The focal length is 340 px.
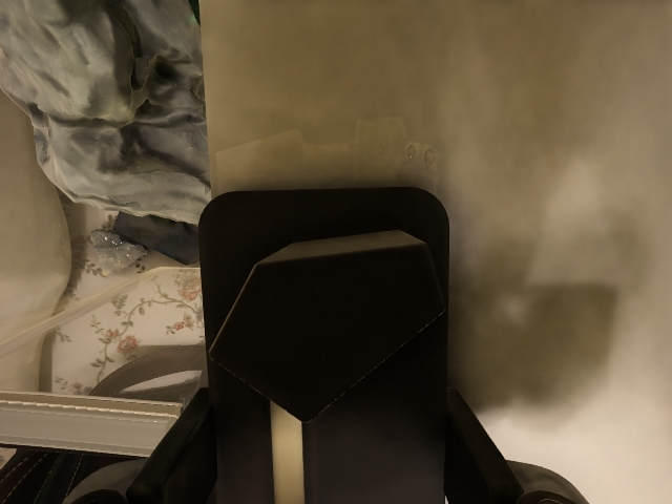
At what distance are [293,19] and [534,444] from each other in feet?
0.447

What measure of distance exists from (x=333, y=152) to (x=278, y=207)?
24mm

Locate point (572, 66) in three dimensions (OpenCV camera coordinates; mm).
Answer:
(60, -47, 87)

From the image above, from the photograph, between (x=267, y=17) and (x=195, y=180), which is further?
(x=195, y=180)

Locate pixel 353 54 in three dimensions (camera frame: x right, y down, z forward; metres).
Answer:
(0.005, -0.052, 0.089)

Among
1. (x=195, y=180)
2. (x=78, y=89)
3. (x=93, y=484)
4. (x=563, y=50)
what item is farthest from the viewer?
(x=195, y=180)

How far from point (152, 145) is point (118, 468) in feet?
0.881

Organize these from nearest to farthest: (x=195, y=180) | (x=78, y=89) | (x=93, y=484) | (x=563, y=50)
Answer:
1. (x=93, y=484)
2. (x=563, y=50)
3. (x=78, y=89)
4. (x=195, y=180)

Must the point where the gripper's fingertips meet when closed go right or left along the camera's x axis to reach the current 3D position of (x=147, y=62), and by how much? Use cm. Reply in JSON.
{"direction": "left", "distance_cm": 9.3}

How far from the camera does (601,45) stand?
8.6 cm

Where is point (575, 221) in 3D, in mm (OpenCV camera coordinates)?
(64, -8, 91)

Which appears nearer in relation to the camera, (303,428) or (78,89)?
(303,428)

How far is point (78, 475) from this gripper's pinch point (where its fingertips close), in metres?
0.391

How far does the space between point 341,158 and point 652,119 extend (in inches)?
3.16

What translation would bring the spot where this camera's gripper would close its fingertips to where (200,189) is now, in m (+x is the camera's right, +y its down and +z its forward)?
(-0.103, -0.097, 0.159)

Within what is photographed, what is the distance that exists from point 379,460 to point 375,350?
2.08 inches

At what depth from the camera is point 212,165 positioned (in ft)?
0.310

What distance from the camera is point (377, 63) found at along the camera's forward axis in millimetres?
89

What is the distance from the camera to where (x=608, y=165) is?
0.089 metres

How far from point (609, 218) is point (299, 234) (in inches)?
3.24

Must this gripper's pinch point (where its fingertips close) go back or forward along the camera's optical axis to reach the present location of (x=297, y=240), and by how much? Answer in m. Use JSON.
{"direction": "back", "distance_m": 0.023}

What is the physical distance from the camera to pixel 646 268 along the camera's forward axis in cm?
9.1

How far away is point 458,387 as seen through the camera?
0.322 feet

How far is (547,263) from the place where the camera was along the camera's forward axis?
9.3cm

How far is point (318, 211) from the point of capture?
8.0cm

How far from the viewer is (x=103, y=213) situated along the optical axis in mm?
419
